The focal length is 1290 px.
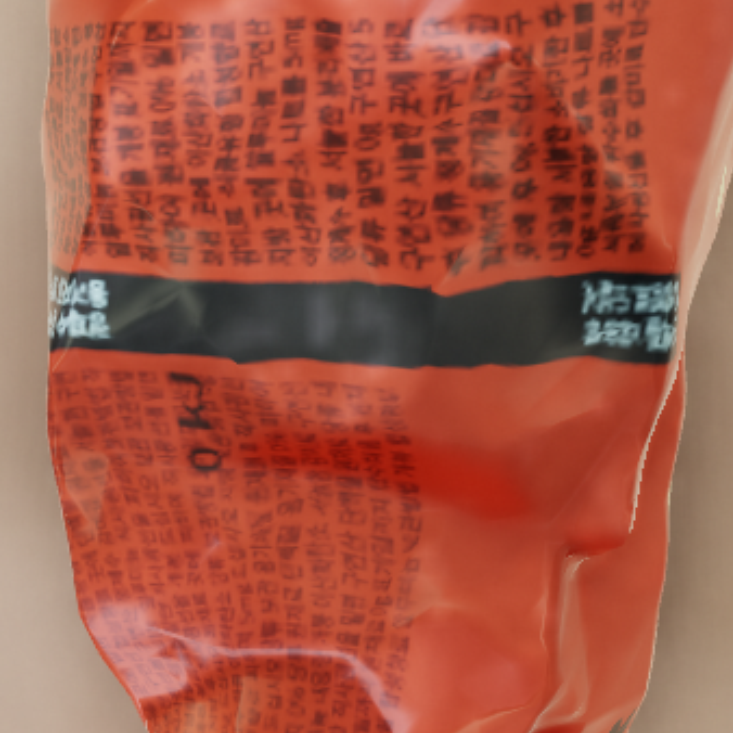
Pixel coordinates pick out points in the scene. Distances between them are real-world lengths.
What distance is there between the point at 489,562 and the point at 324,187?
0.109 ft

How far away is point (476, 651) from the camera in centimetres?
10.1

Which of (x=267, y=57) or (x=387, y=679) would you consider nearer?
(x=267, y=57)

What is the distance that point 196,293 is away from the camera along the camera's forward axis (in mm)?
87

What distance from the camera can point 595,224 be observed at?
3.26 inches

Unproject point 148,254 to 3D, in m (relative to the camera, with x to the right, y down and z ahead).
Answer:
(-0.014, -0.007, 0.086)

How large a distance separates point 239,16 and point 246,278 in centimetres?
1.7

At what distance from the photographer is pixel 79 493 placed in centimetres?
9.7

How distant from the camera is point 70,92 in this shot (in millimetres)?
87

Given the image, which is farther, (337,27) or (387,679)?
(387,679)

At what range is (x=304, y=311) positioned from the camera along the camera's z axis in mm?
86

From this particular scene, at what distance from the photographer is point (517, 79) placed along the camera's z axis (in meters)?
0.08

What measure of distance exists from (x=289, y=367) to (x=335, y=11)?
0.02m

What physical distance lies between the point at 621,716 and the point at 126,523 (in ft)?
0.16

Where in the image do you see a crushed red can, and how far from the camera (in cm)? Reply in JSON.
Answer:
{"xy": [309, 142], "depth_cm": 8.0}

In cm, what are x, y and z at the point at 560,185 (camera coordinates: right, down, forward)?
(1.2, -1.1, 8.1)

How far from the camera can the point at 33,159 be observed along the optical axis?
0.13m
